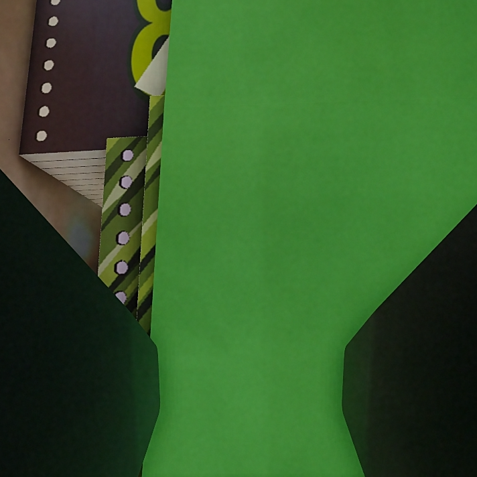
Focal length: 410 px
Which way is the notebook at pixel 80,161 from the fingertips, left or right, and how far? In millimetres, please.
left by 50 mm
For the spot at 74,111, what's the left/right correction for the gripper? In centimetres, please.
left by 5.0 cm
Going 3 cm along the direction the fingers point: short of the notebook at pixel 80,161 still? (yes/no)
yes
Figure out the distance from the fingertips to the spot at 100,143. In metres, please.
0.077 m
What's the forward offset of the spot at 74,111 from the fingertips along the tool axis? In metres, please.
0.058 m
